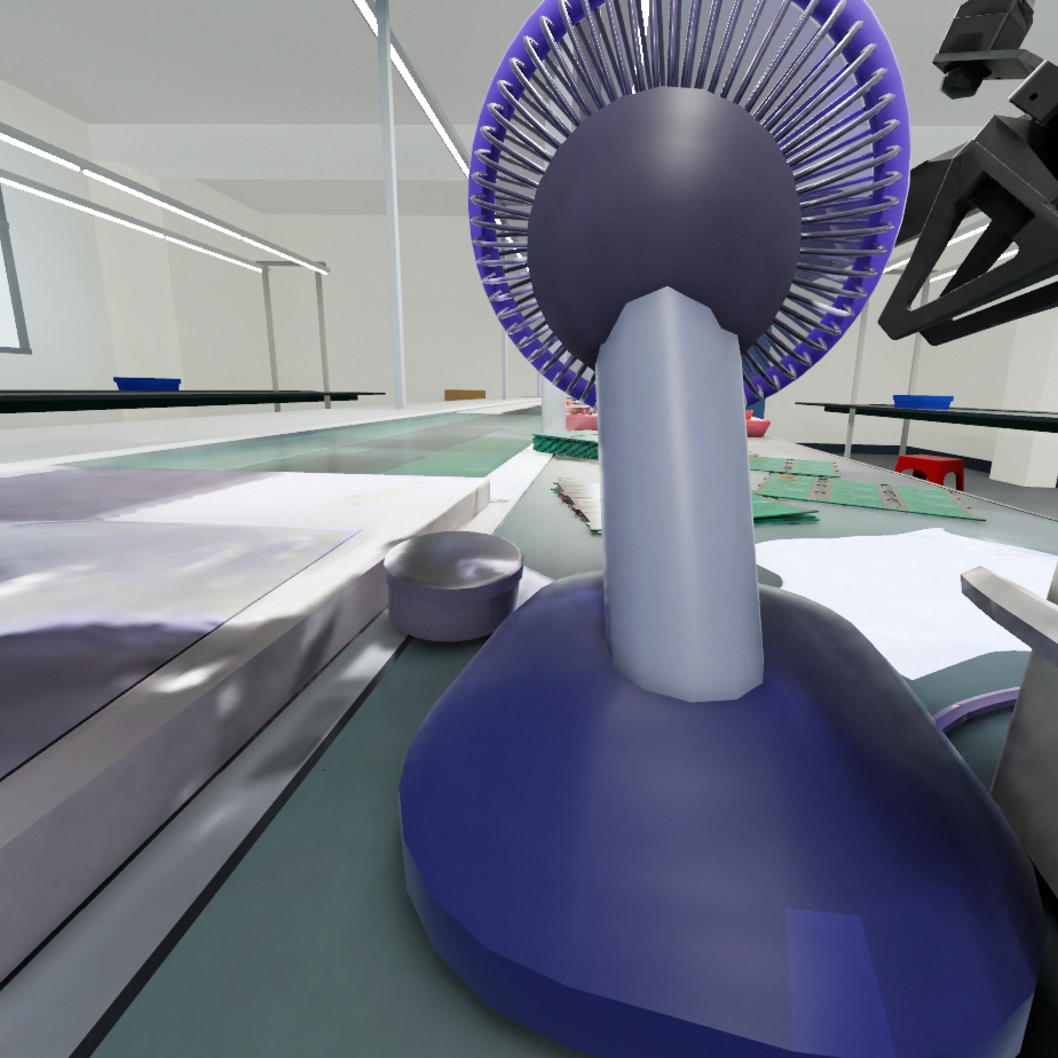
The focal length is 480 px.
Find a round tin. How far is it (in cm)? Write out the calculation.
Pixel: (484, 568)
Edges: (388, 586), (519, 586)
Size in the image = 519 − 388 = 131 px
True size ≈ 4.0 cm
Depth = focal length × true size / size in the image = 480 × 4.0 / 131 = 14.7 cm
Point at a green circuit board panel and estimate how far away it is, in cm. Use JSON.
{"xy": [837, 492], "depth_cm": 39.0}
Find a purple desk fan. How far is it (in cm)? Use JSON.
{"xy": [669, 728], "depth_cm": 7.7}
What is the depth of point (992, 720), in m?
0.12
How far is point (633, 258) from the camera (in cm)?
9.0
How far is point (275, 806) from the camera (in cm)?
8.9
